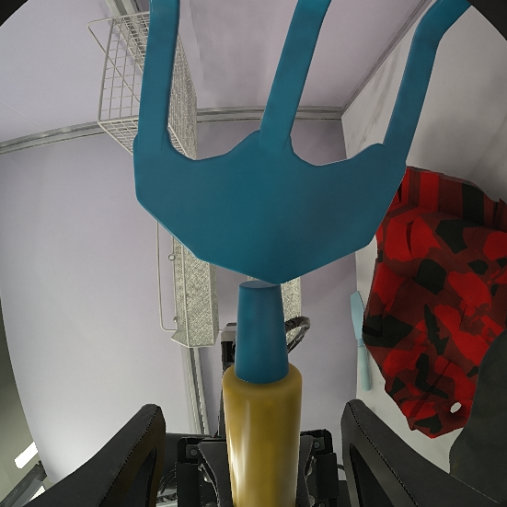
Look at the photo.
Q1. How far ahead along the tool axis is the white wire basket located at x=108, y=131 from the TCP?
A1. It's 28.1 centimeters.

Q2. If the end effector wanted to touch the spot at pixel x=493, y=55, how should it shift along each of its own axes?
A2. Looks like 22.9 centimeters right, 17.7 centimeters up and 17.7 centimeters forward.

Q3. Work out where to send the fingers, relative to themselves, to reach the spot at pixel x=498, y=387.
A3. Approximately 13.7 centimeters right, 3.3 centimeters down and 1.8 centimeters forward.

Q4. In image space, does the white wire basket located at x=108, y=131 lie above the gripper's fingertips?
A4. Yes.

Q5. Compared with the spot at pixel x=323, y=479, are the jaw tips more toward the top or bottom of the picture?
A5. The jaw tips are nearer the top of the picture than the spot at pixel x=323, y=479.

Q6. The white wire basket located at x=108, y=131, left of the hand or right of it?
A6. Confirmed: left.

